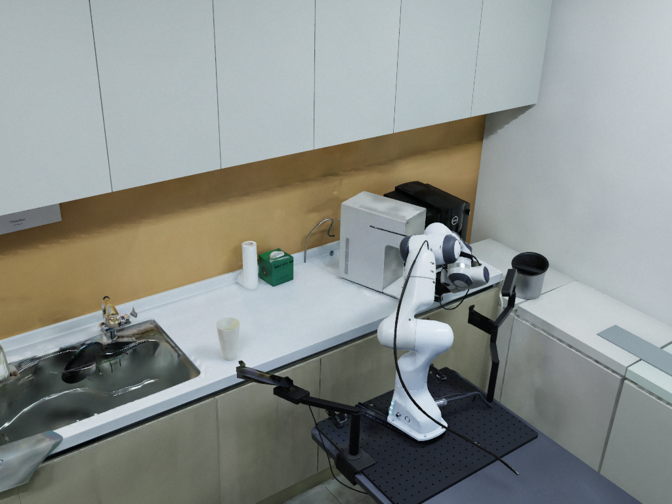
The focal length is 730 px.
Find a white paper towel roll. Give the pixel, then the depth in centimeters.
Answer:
[249,281], 321.4 centimeters

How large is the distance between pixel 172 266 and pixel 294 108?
2.837 ft

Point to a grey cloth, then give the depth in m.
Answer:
(35, 447), 2.301 m

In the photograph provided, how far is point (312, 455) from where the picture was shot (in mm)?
3165

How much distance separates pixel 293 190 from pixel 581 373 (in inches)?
59.68

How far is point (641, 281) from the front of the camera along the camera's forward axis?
3378mm

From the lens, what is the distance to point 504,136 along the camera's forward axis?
383.6 centimetres

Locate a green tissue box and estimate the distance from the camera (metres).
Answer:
(284,264), 3.261 metres

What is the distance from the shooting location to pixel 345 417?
2.618 metres

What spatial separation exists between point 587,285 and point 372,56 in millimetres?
1623

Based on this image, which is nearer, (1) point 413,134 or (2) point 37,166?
(2) point 37,166

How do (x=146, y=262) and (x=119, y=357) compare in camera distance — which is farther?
(x=146, y=262)

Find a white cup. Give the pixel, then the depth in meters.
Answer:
[229,350], 2.729 meters

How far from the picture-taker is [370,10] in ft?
9.219

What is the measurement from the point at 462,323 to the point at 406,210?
26.61 inches

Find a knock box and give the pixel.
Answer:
[523, 260]

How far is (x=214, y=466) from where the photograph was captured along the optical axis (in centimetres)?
283.6

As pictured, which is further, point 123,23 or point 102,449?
point 102,449

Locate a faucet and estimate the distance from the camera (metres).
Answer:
[109, 333], 2.861 metres

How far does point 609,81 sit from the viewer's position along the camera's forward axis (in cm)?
326.1

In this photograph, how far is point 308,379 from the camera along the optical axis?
2959 millimetres

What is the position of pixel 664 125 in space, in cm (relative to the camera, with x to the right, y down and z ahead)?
(138.8, -53.4, 310.1)

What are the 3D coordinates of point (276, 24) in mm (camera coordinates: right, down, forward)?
(-210, -804, 2594)
